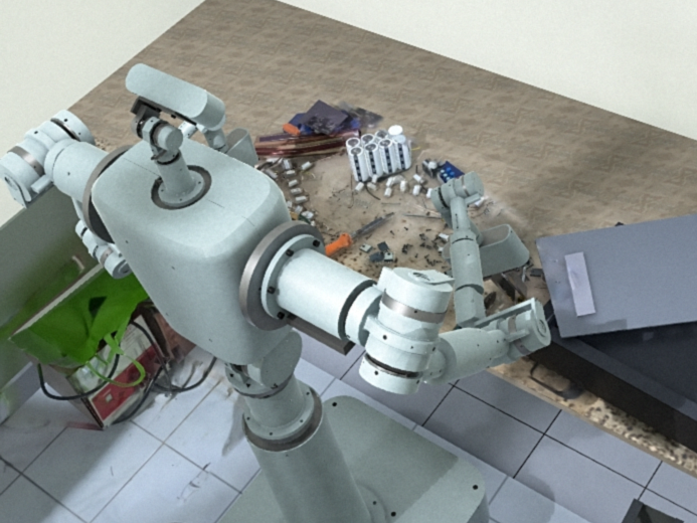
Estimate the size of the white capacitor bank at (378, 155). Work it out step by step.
Actual size ≈ 14.8 cm
Edge pixels: (350, 164), (409, 147)
Size in the image = √((409 − 350)² + (164 − 147)²) = 61 px
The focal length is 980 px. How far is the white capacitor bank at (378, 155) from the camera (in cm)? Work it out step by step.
Distance from the camera = focal length × actual size ÷ size in the image = 980 × 14.8 ÷ 61 = 237.8 cm
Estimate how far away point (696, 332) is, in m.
1.864
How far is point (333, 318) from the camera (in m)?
1.315
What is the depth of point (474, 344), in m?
1.473
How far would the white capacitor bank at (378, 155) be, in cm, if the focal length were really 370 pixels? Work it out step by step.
Distance from the camera = focal length × actual size ÷ size in the image = 370 × 14.8 ÷ 61 = 89.8 cm
